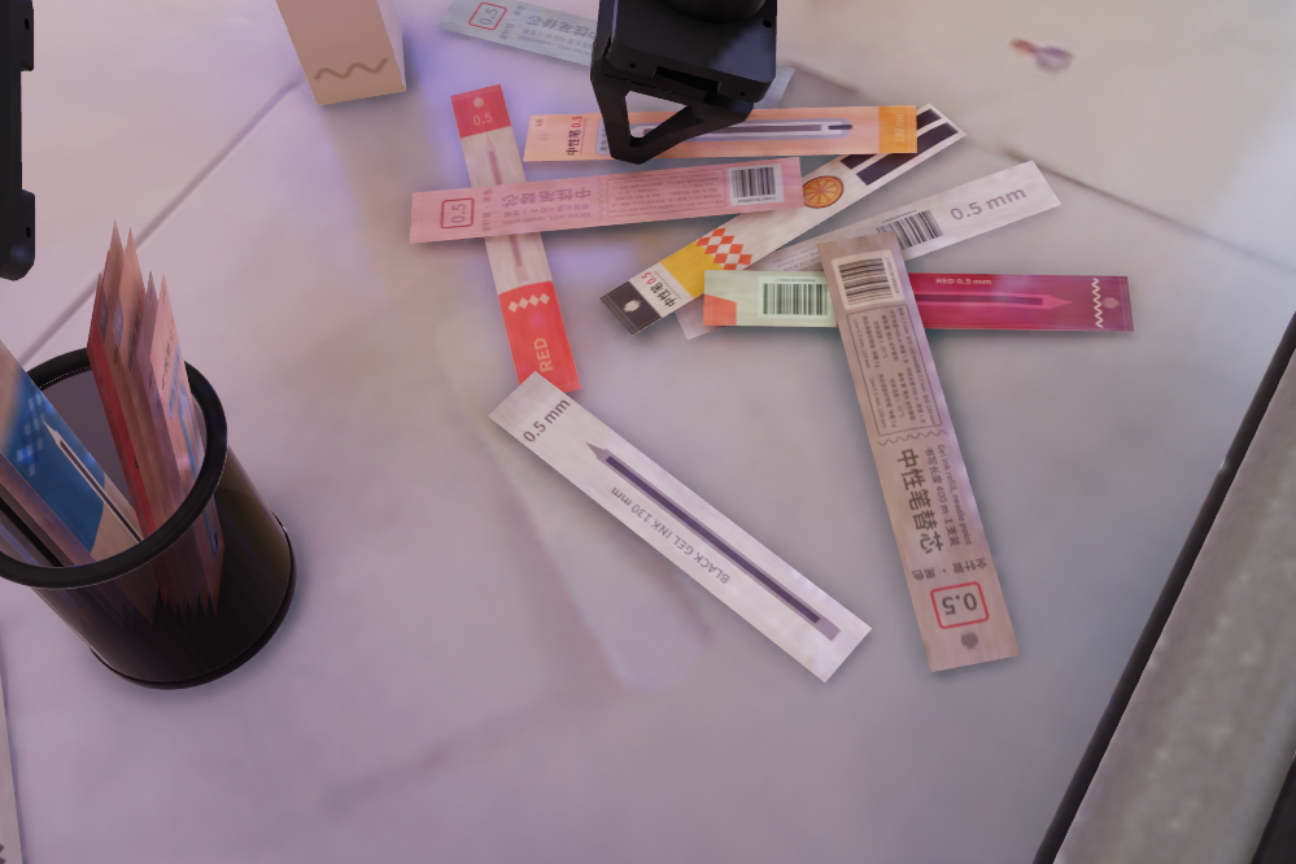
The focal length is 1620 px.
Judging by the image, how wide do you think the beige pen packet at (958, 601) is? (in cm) 3.4 centimeters
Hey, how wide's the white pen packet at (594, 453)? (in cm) 2.7 centimeters
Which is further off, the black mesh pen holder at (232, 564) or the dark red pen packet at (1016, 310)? the dark red pen packet
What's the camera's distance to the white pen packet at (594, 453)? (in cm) 63.4 centimeters
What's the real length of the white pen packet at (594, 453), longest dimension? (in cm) 17.3 centimeters
